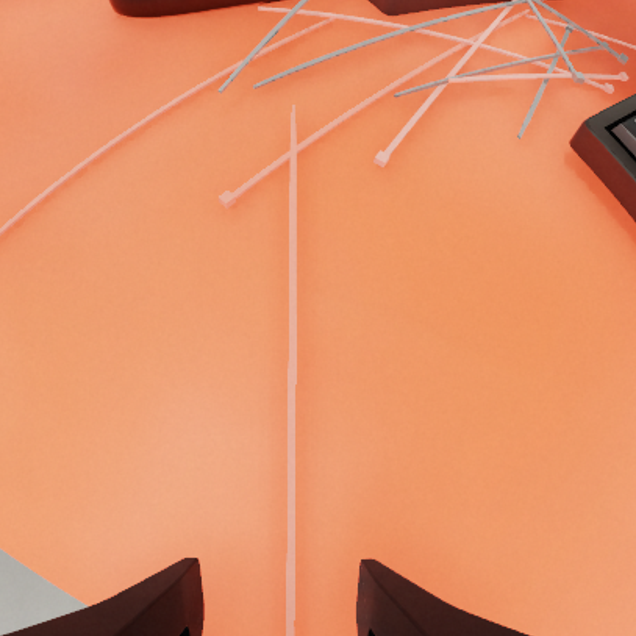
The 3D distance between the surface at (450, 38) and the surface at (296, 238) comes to 13.5 cm.
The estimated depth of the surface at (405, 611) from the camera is 5.3 cm.
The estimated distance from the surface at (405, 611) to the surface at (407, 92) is 18.0 cm.
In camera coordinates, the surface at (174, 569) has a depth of 7.2 cm.
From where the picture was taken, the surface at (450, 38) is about 20.1 cm away.
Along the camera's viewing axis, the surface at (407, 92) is 18.0 cm out.
